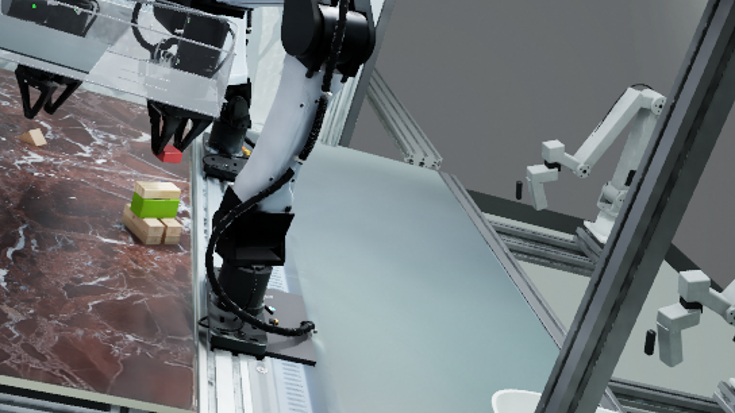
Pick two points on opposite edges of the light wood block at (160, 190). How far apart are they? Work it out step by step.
Real size ≈ 6.6 cm
Edges: (133, 189), (180, 191)
Apparent size = √((180 - 133)² + (191 - 189)²) = 47 px
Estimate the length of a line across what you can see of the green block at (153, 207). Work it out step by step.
Real size ≈ 6.6 cm
Edges: (131, 203), (176, 212)
Apparent size = √((176 - 131)² + (212 - 203)²) = 46 px
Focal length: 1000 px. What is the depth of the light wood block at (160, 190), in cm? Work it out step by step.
Depth = focal length · real size / apparent size = 1000 · 6.6 / 47 = 140.4 cm
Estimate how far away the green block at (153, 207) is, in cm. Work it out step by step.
Depth = focal length · real size / apparent size = 1000 · 6.6 / 46 = 143.5 cm
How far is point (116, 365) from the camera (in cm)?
110.0
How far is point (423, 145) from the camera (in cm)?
245.8
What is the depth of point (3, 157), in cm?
154.9
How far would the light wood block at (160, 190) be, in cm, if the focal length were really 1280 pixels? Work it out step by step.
Depth = focal length · real size / apparent size = 1280 · 6.6 / 47 = 179.7 cm
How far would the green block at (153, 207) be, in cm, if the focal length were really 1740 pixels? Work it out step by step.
Depth = focal length · real size / apparent size = 1740 · 6.6 / 46 = 249.7 cm
